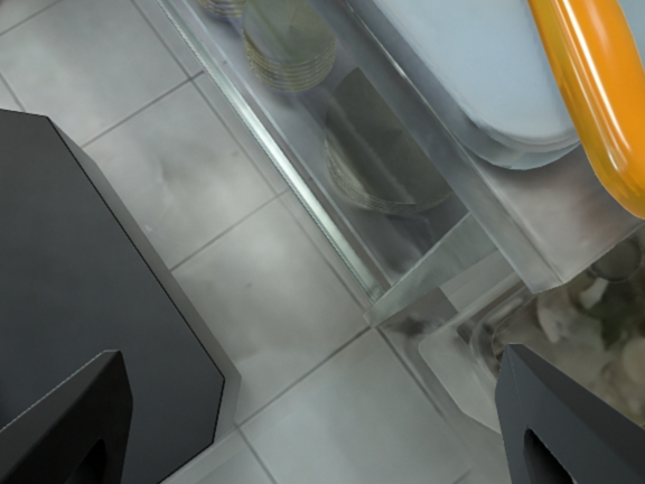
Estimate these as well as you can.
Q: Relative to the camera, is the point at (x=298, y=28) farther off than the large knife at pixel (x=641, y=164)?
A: Yes.
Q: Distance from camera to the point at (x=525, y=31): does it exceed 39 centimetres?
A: No.
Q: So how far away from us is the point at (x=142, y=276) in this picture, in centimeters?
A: 85.4
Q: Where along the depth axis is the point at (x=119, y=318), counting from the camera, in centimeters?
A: 84.1
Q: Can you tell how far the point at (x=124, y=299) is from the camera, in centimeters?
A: 84.7
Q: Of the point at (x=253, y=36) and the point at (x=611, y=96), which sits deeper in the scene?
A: point at (x=253, y=36)
